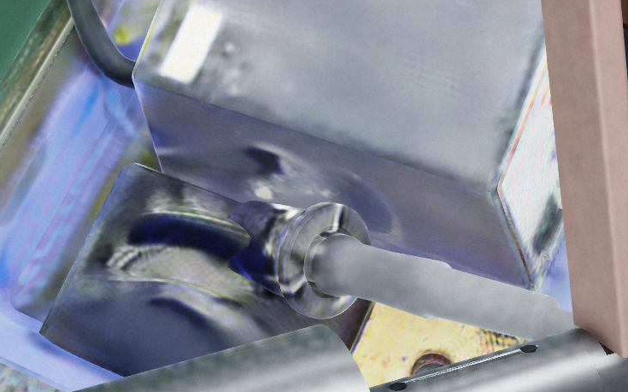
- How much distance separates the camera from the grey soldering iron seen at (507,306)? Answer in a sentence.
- The camera is 62.7 centimetres from the grey soldering iron seen at (507,306).
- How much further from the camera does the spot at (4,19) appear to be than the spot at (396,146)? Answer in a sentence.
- The spot at (4,19) is 15.2 centimetres farther back.
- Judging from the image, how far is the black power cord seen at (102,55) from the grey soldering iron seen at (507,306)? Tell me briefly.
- Looks like 23.6 centimetres.
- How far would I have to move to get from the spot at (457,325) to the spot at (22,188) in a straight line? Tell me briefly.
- Somewhere around 18.7 centimetres.
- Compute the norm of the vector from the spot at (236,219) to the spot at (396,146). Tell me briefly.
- 7.1 centimetres or so.
